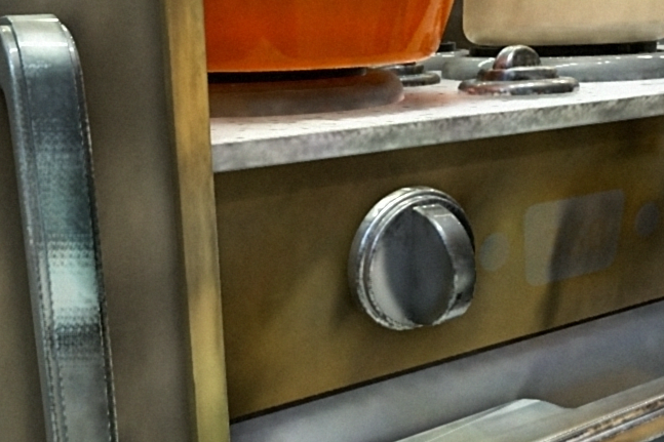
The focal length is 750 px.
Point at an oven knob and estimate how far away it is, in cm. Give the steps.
Position in the image: (439, 240)
Opposite edges: (419, 196), (419, 325)
Apparent size = 325 − 196 = 129 px
Real size ≈ 4.8 cm
Depth = focal length × real size / apparent size = 750 × 4.8 / 129 = 27.9 cm
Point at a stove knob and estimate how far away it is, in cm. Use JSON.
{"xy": [531, 67], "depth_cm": 33.4}
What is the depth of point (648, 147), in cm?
33.5
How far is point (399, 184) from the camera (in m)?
0.277
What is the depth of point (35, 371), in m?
0.231
